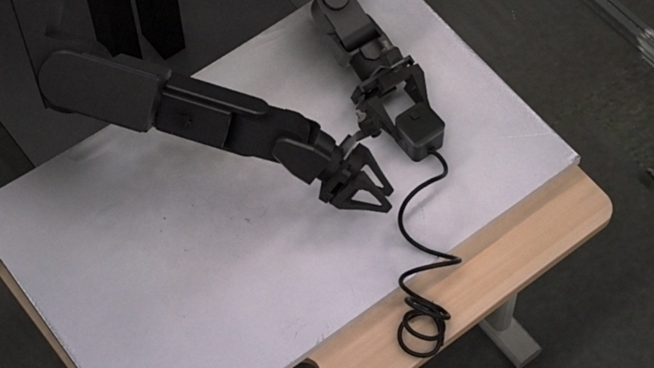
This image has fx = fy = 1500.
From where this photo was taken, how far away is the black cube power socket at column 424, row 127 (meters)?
About 2.27 meters
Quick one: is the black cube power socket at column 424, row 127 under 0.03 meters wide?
Nope
